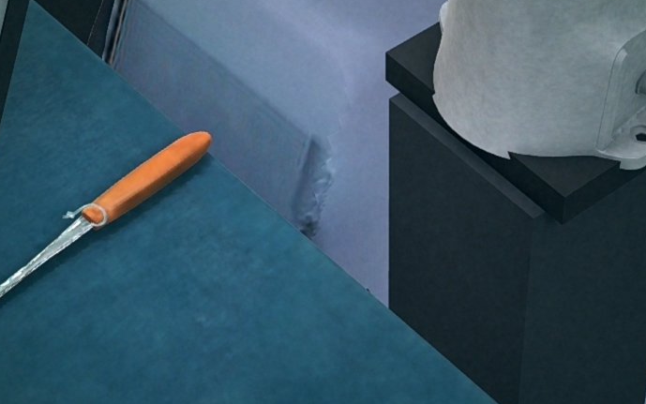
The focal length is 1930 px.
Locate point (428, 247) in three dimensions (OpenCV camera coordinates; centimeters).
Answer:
(7.3, 3.2, 133.7)

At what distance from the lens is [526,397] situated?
4.414 feet

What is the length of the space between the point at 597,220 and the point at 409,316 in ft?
0.68

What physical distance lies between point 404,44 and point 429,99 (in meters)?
0.05

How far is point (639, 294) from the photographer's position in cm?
136.7

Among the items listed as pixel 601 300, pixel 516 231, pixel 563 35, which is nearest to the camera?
pixel 563 35

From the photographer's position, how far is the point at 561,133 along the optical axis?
119.3 centimetres

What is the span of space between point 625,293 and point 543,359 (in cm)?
7.9

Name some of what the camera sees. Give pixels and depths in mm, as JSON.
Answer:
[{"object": "silver ladle", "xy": [159, 176], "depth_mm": 1212}]

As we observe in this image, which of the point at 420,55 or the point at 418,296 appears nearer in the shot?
the point at 420,55

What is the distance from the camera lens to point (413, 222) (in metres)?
1.34

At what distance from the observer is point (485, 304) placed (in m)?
1.31

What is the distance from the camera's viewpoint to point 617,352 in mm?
1400

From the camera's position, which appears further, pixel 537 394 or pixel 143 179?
pixel 537 394

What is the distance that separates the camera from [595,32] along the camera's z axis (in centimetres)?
114.8

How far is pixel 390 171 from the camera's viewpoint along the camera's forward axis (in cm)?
132.7

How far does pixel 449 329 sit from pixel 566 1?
32.4 centimetres

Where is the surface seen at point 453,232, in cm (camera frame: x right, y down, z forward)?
(8.7, 2.1, 129.7)
